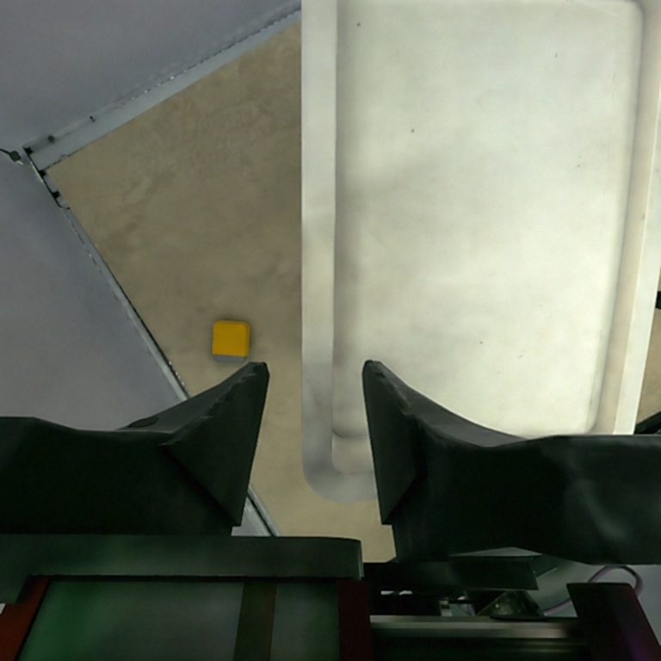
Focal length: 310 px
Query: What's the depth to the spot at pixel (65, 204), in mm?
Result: 400mm
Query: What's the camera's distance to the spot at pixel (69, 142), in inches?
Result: 15.3in
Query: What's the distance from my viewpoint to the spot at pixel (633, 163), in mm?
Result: 169mm
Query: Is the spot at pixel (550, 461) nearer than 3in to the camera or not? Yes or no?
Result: yes
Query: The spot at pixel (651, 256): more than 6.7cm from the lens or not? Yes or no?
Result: yes
